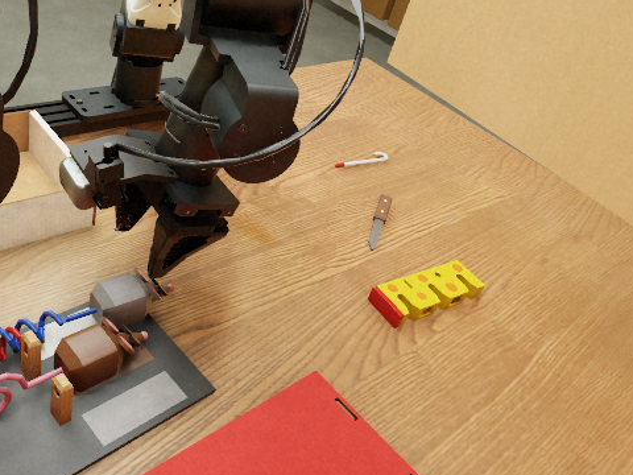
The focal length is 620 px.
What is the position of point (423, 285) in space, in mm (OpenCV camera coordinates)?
(121, 55, 728)

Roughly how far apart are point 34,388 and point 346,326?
31.8 centimetres

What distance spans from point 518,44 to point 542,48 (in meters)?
0.044

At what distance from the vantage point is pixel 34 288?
57.9 cm

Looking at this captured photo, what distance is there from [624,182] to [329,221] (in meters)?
0.520

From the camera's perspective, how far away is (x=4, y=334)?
1.592 feet

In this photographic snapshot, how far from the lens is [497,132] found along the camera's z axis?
46.08 inches

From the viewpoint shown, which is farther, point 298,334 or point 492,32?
point 492,32

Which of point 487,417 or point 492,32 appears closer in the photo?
point 487,417

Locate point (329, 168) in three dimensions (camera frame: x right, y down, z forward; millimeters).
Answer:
(17, -102, 914)

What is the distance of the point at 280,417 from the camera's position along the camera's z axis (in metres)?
0.500

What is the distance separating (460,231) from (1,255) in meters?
0.589

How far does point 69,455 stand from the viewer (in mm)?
459

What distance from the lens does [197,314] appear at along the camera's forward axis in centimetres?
61.7

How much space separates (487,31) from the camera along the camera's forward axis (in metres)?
1.139

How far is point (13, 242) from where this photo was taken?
1.988 feet
